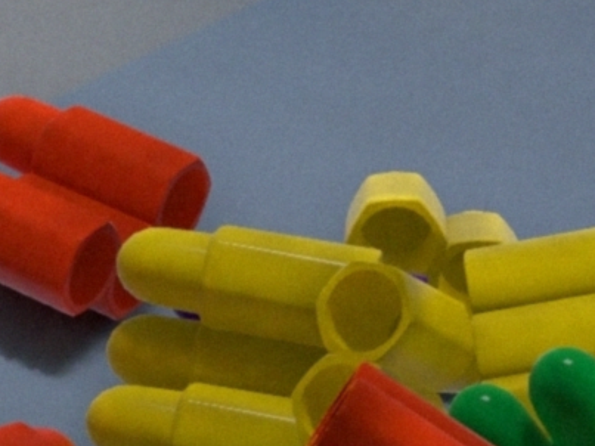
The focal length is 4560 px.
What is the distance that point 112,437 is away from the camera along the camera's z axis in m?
0.671

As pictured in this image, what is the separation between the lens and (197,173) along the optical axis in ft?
2.358

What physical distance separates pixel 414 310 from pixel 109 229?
68 millimetres

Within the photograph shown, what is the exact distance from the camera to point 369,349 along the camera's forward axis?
66.6cm

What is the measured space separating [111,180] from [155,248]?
0.133 feet

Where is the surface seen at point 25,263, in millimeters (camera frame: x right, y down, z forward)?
(-41, 6, 695)

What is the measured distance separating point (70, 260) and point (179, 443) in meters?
0.040

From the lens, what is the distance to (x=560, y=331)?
667 mm

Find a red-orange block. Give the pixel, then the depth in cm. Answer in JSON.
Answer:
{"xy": [67, 244], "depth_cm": 69.2}

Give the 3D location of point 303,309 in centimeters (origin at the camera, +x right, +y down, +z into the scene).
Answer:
(0.1, 1.3, 67.0)

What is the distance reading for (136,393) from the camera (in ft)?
2.205

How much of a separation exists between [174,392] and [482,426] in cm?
5.6

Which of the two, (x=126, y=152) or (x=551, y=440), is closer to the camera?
(x=551, y=440)

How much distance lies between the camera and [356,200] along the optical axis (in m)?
0.710

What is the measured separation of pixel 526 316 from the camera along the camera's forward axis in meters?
0.670

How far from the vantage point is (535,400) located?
63.6 centimetres

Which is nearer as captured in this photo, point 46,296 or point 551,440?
point 551,440
